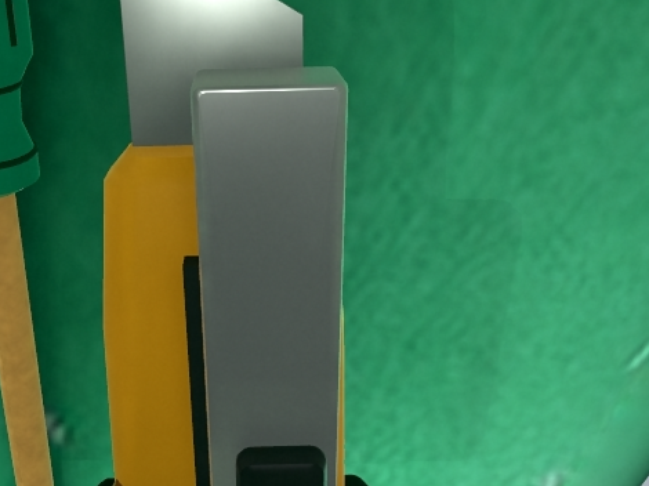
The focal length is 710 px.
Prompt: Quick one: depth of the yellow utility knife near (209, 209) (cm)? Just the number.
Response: 6.7

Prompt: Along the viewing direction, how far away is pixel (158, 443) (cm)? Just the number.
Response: 8.0

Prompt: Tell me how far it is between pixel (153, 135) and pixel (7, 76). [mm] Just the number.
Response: 52

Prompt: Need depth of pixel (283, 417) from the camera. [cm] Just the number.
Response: 7.8

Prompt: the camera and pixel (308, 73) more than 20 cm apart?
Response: No.

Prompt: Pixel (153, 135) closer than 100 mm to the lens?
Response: Yes.

